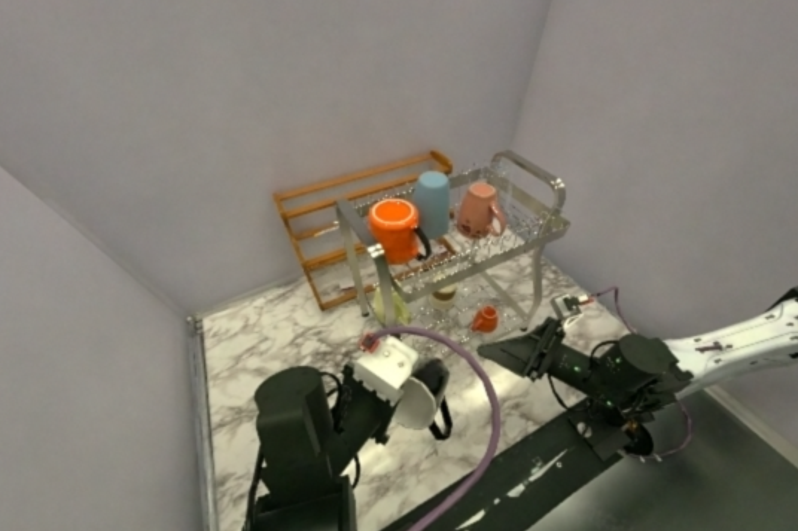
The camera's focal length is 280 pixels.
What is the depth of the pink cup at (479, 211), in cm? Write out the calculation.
Real size ≈ 7.0 cm
Endpoints: (460, 211), (499, 211)
Apparent size = 499 - 460 = 39 px
Depth = focal length · real size / apparent size = 280 · 7.0 / 39 = 50.3 cm
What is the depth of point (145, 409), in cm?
57.5
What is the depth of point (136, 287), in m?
0.721
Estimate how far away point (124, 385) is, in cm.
55.1
